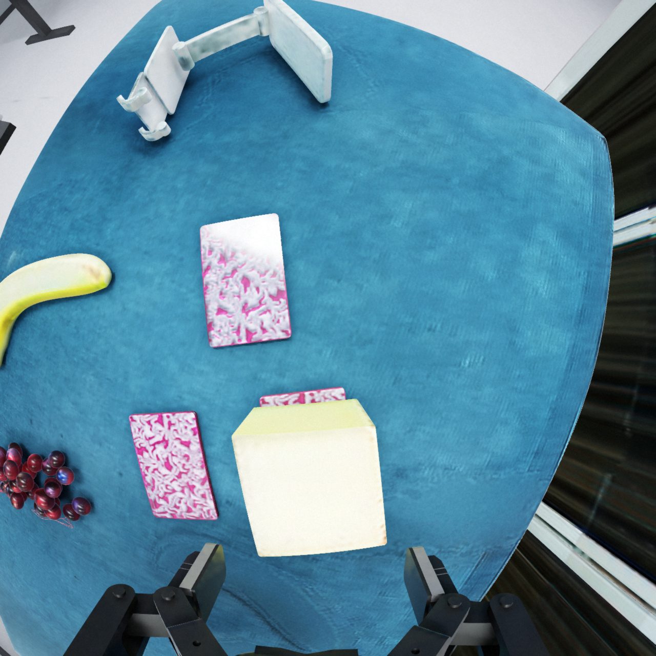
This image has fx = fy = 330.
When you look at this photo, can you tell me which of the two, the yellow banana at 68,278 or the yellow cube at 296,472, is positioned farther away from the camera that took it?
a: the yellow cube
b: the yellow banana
b
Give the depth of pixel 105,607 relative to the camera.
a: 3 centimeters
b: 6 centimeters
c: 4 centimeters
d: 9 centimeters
b
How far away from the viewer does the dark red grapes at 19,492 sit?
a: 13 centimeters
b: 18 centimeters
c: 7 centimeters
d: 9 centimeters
b
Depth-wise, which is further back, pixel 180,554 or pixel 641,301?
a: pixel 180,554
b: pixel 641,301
b
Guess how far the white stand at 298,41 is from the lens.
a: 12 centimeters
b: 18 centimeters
b
